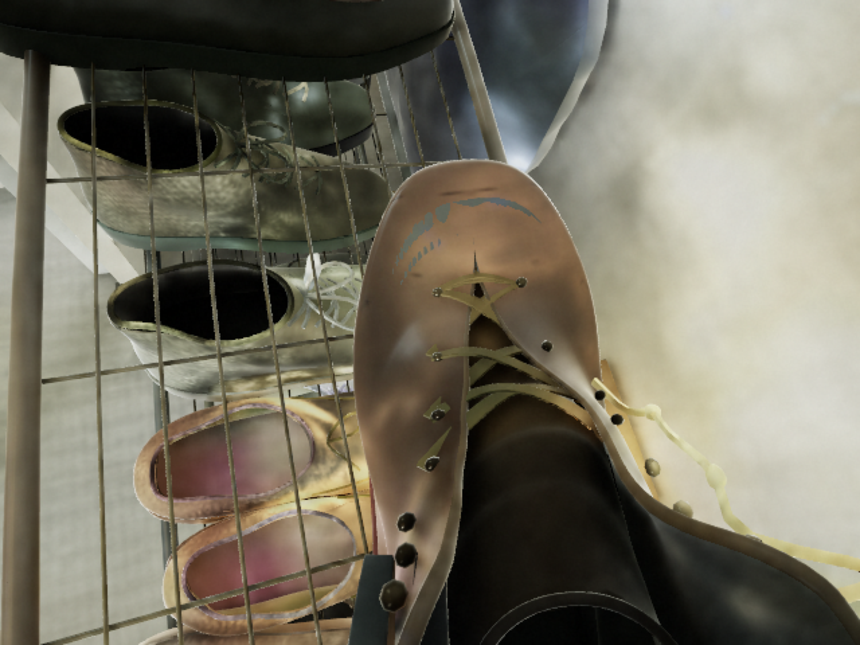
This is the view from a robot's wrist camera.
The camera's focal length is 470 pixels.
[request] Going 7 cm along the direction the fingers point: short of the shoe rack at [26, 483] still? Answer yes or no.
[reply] Yes
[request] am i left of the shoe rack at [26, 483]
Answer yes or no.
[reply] No
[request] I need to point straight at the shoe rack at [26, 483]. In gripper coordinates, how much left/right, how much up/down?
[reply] 17.3 cm left, 2.2 cm down
